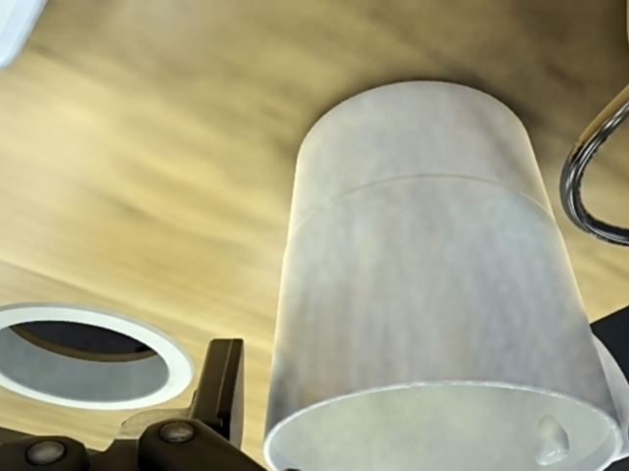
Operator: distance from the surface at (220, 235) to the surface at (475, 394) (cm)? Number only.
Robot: 9.2
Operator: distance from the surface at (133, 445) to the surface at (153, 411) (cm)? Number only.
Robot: 1.1
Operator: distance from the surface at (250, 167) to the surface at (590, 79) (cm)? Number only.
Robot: 9.1
